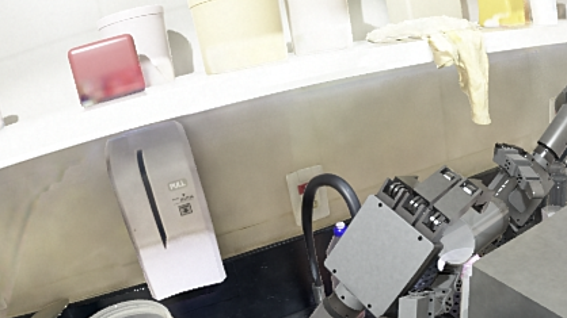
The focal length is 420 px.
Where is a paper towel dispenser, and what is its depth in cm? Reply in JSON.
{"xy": [185, 241], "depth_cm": 69.8}
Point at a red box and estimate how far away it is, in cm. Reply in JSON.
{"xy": [92, 79], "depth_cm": 47.6}
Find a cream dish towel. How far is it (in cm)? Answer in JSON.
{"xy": [467, 35], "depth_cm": 52.8}
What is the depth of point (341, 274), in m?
0.465
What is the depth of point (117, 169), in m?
0.640
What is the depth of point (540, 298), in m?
0.161
